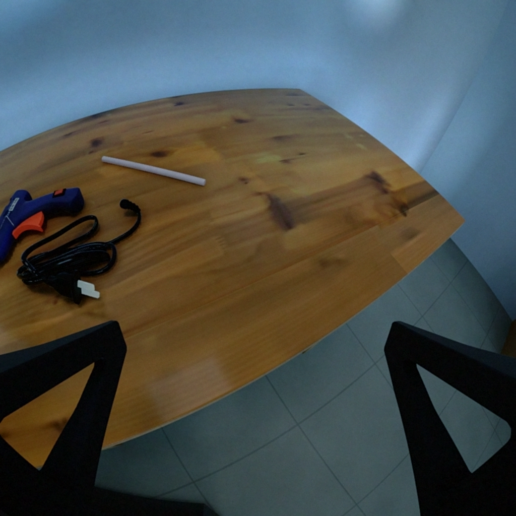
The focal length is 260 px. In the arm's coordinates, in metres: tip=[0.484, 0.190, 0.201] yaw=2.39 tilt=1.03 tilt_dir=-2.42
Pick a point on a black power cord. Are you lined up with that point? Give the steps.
Black power cord: at (70, 287)
Going straight down, the gripper lands at: (233, 382)
Gap right in the picture ≈ -0.130 m
Gap up in the picture ≈ 0.048 m
Picture right, in the arm's axes = (cos(yaw), sin(yaw)) = (cos(2.39), sin(2.39)) = (-0.731, 0.683)
Picture up, in the arm's axes = (-sin(yaw), cos(yaw)) = (-0.683, -0.731)
Move = gap right × picture right + gap up × picture up = -0.130 × (-0.731, 0.683) + 0.048 × (-0.683, -0.731) = (0.062, -0.124) m
New position = tip + move = (0.484, 0.190) + (0.062, -0.124) = (0.546, 0.066) m
Distance to move = √(0.062² + (-0.124)²) = 0.139 m
Lined up (within 0.02 m)? 0.139 ≥ 0.02, so no
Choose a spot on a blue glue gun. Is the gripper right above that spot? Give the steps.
Blue glue gun: at (19, 210)
Going straight down, the gripper lands at: (233, 382)
Gap right in the picture ≈ -0.241 m
Gap up in the picture ≈ 0.125 m
Picture right, in the arm's axes = (cos(yaw), sin(yaw)) = (cos(2.39), sin(2.39)) = (-0.731, 0.683)
Picture up, in the arm's axes = (-sin(yaw), cos(yaw)) = (-0.683, -0.731)
Move = gap right × picture right + gap up × picture up = -0.241 × (-0.731, 0.683) + 0.125 × (-0.683, -0.731) = (0.091, -0.256) m
New position = tip + move = (0.484, 0.190) + (0.091, -0.256) = (0.575, -0.066) m
Distance to move = √(0.091² + (-0.256)²) = 0.272 m
Lined up (within 0.02 m)? 0.272 ≥ 0.02, so no
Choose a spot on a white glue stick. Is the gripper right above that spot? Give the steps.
White glue stick: at (186, 178)
Going straight down, the gripper lands at: (233, 382)
Gap right in the picture ≈ -0.064 m
Gap up in the picture ≈ 0.206 m
Picture right, in the arm's axes = (cos(yaw), sin(yaw)) = (cos(2.39), sin(2.39)) = (-0.731, 0.683)
Picture up, in the arm's axes = (-sin(yaw), cos(yaw)) = (-0.683, -0.731)
Move = gap right × picture right + gap up × picture up = -0.064 × (-0.731, 0.683) + 0.206 × (-0.683, -0.731) = (-0.094, -0.194) m
New position = tip + move = (0.484, 0.190) + (-0.094, -0.194) = (0.390, -0.004) m
Distance to move = √((-0.094)² + (-0.194)²) = 0.216 m
Lined up (within 0.02 m)? 0.216 ≥ 0.02, so no
